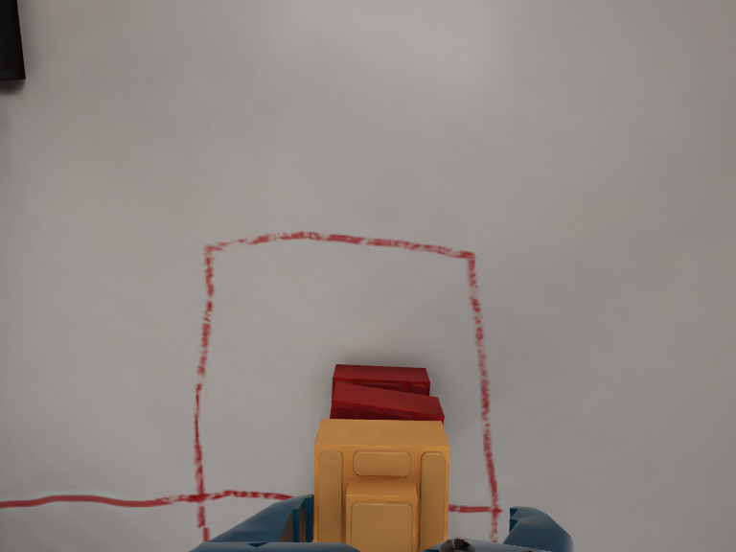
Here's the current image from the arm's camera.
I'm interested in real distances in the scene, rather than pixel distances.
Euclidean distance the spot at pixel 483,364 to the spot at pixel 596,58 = 11.1 cm
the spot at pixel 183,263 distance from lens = 23.4 cm
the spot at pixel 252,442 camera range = 24.0 cm
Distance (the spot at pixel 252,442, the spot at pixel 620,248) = 14.7 cm
